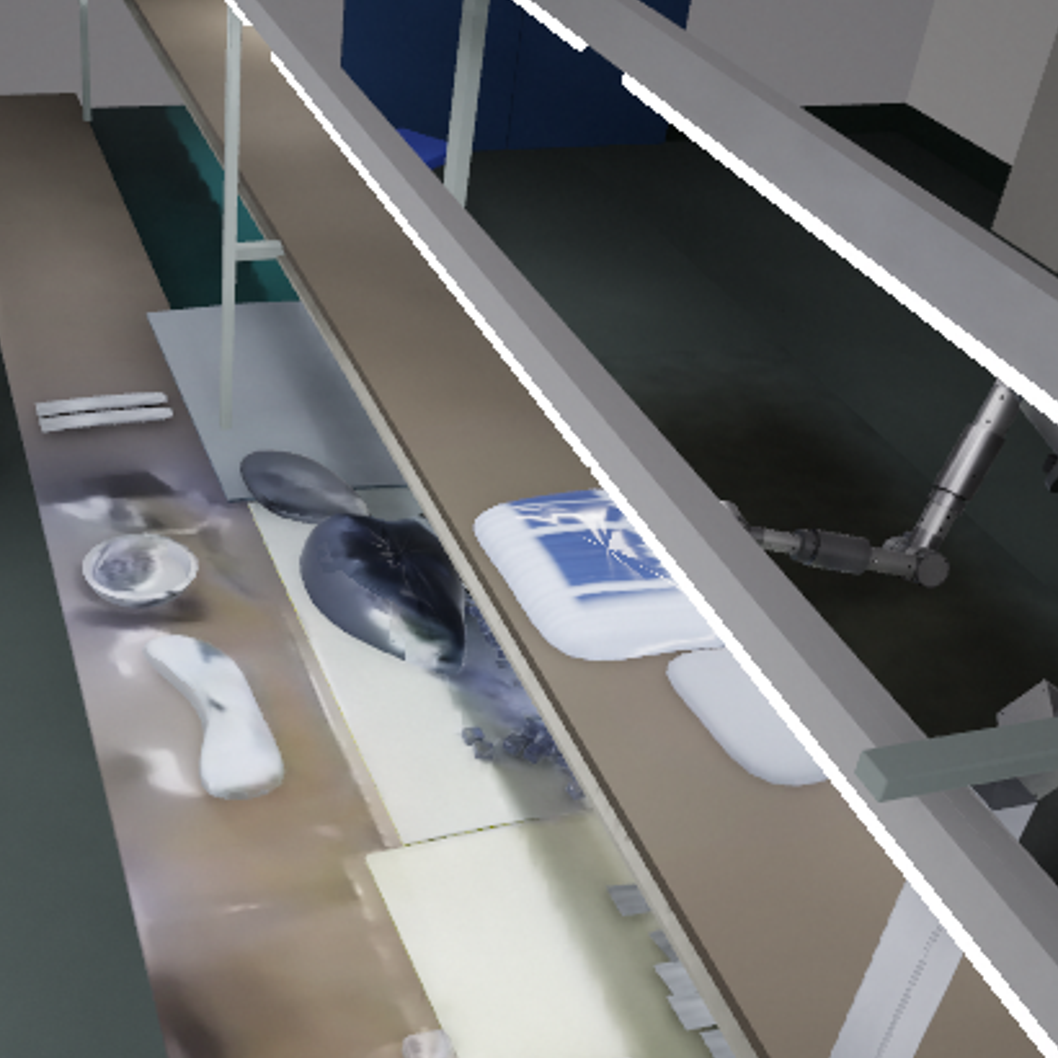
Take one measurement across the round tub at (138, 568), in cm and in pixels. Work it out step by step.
Real size ≈ 19.8 cm
Edges: (83, 571), (196, 571)
Size in the image = 196 - 83 = 113 px
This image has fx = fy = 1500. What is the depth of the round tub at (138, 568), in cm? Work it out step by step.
Depth = focal length * real size / size in the image = 1500 * 19.8 / 113 = 262.8 cm
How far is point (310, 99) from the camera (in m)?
2.064
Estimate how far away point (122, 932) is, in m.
3.007
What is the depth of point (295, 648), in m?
2.554
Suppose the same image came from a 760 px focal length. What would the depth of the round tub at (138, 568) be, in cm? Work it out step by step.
Depth = focal length * real size / size in the image = 760 * 19.8 / 113 = 133.2 cm
